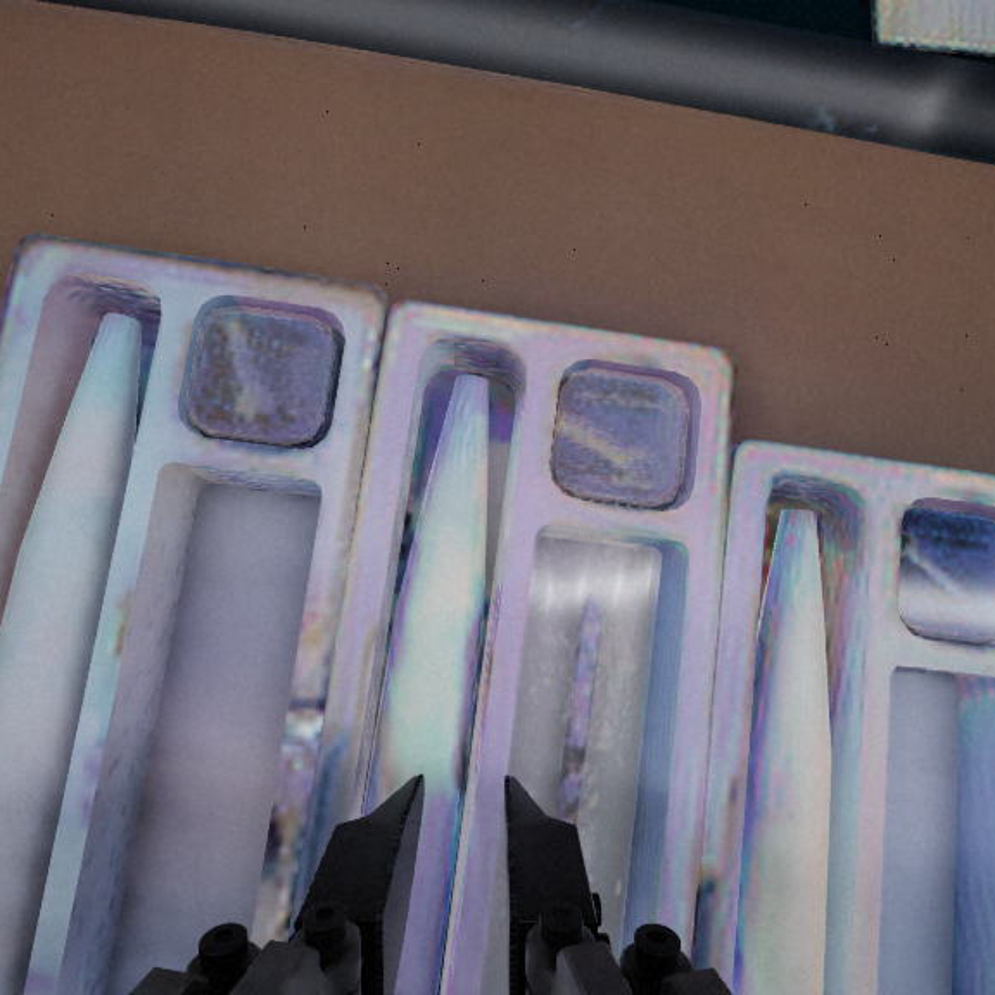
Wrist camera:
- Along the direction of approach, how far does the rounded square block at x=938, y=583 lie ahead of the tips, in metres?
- 0.046 metres
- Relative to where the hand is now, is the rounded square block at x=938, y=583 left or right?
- right
